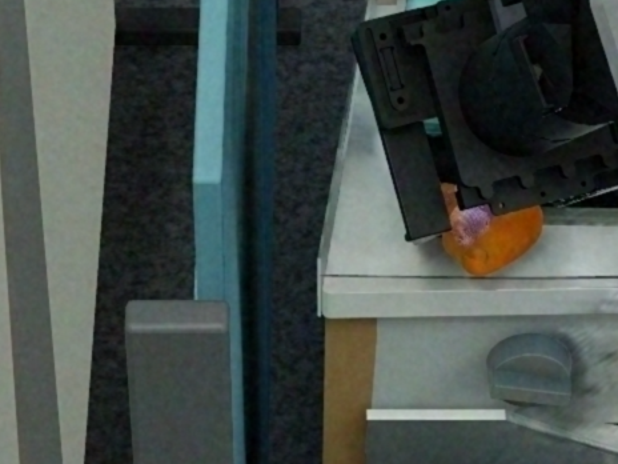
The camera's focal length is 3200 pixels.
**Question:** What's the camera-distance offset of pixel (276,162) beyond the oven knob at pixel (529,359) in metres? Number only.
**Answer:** 0.95

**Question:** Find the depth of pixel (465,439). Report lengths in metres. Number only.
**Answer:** 1.61

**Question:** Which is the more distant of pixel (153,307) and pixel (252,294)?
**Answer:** pixel (252,294)

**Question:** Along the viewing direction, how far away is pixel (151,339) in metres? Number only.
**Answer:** 1.34

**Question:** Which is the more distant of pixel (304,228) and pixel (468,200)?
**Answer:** pixel (304,228)

